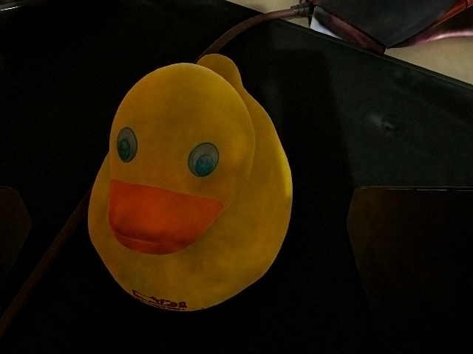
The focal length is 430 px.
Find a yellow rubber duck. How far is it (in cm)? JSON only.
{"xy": [191, 260], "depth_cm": 10.9}
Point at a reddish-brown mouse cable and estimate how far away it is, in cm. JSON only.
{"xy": [69, 226], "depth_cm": 13.9}
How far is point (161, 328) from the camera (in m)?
0.128
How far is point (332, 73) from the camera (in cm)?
17.8
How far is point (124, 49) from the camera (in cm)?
18.2
